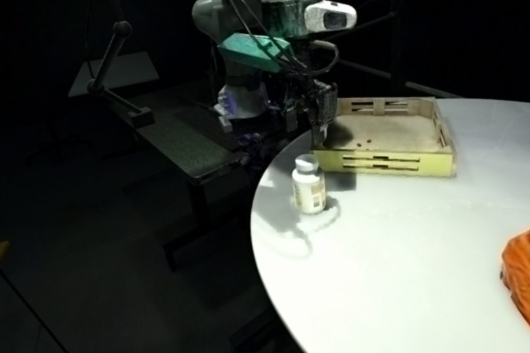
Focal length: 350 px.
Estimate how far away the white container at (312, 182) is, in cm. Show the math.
True size ≈ 5.4 cm
Opposite edges: (294, 191), (324, 189)
Size in pixels = √((324 - 294)² + (191 - 189)²) = 30 px
Depth = focal length · true size / size in pixels = 350 · 5.4 / 30 = 63.0 cm
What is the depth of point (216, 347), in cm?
154.1
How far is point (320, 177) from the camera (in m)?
0.601
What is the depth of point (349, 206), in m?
0.636
